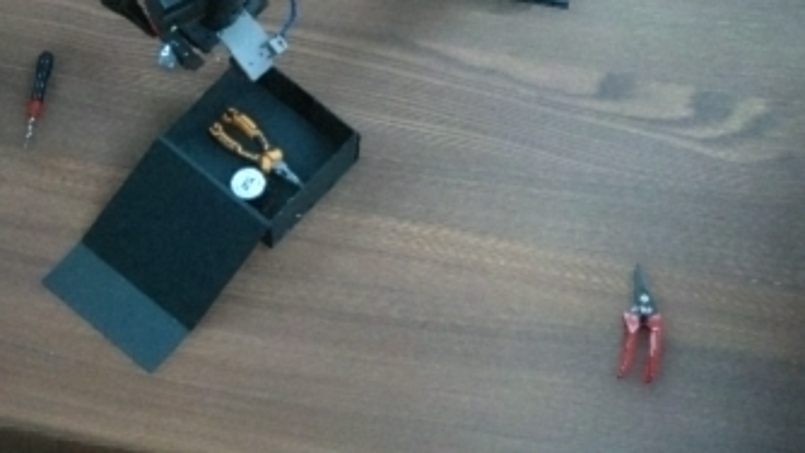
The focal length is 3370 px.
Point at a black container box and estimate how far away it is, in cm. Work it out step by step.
Location: (128, 292)
Endpoints: (89, 324), (310, 94)
Apparent span = sqrt((310 - 89)^2 + (324 - 94)^2) = 319 px
True span ≈ 43.1 cm
Depth = focal length * true span / apparent span = 3370 * 43.1 / 319 = 455.3 cm
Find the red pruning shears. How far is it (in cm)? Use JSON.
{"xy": [632, 314], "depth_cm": 440.5}
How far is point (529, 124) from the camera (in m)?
4.54
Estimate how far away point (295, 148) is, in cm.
454.3
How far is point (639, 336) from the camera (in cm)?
439.9
